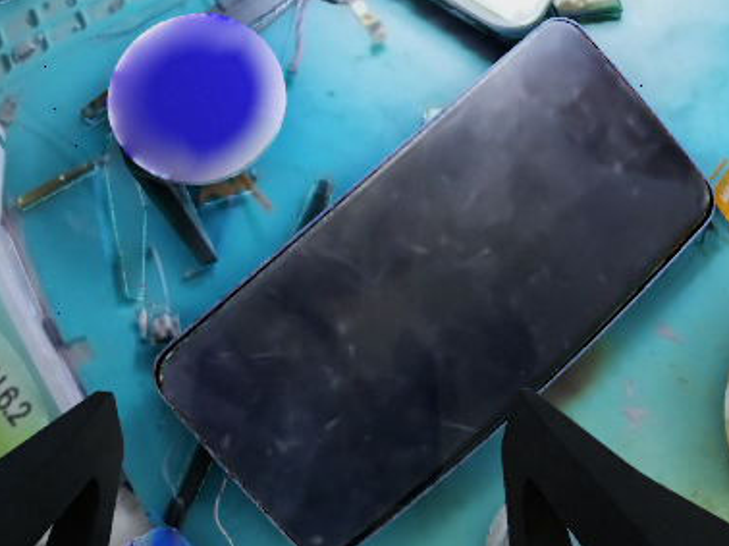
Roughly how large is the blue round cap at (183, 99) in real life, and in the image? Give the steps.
True size ≈ 4.9 cm
Opposite edges: (108, 99), (285, 99)
Apparent size = 285 - 108 = 177 px
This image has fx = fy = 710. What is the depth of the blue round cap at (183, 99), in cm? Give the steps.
Distance = focal length × true size / apparent size = 710 × 4.9 / 177 = 19.7 cm
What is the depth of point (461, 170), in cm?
18.9
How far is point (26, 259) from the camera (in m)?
0.207
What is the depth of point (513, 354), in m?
0.184
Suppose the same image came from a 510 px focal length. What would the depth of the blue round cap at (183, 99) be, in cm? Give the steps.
Distance = focal length × true size / apparent size = 510 × 4.9 / 177 = 14.1 cm
